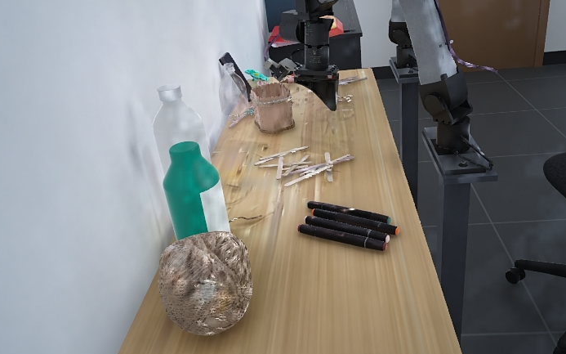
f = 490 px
Taking the twine ball seen at [207, 293] as the reference, the basket seen at [281, 118] is farther away by 61.5 cm.
The clear plastic bottle seen at [231, 87] has a depth from the camera of 131.8 cm.
The image puts pixel [303, 344] at a depth of 59.5 cm.
In this photo, of pixel [561, 320] and pixel [262, 314], the one closer to the camera is pixel [262, 314].
The estimated depth of pixel [225, 291] from the camera is 57.7 cm.
From the lens, pixel [349, 125] is about 118.5 cm away.
The camera sees pixel [354, 11] at a depth of 268.4 cm.
